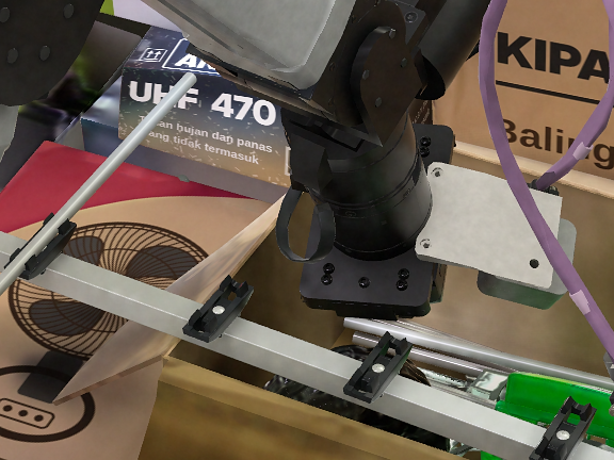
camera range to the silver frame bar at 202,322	38.2 in.
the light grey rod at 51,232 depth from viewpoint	39.8 in.
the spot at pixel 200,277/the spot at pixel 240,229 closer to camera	The spot at pixel 200,277.
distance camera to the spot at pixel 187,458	38.3 in.
